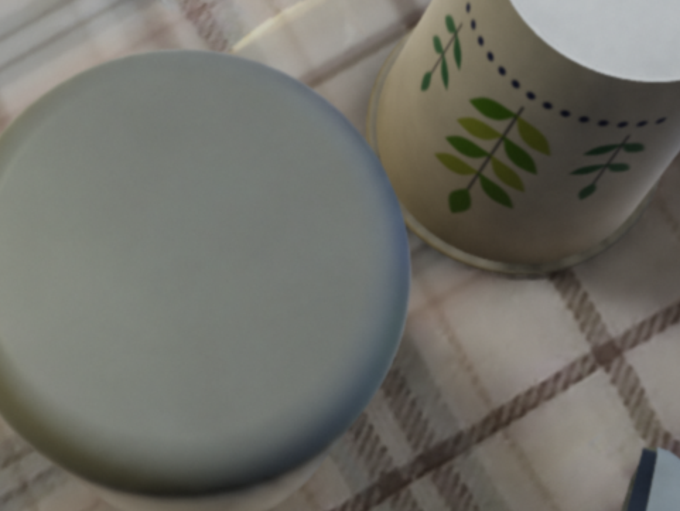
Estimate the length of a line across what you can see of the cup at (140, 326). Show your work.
Physical span ~ 6.7 cm
Edges: (43, 457), (317, 92)
Span in pixels = sqrt((317 - 43)**2 + (457 - 92)**2) = 456 px
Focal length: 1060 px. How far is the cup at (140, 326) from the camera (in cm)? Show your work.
Depth = focal length * physical span / span in pixels = 1060 * 6.7 / 456 = 15.6 cm
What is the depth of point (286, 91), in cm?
15.7
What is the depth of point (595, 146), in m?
0.197
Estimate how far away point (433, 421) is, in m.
0.248
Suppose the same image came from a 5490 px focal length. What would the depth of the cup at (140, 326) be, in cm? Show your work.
Depth = focal length * physical span / span in pixels = 5490 * 6.7 / 456 = 80.7 cm
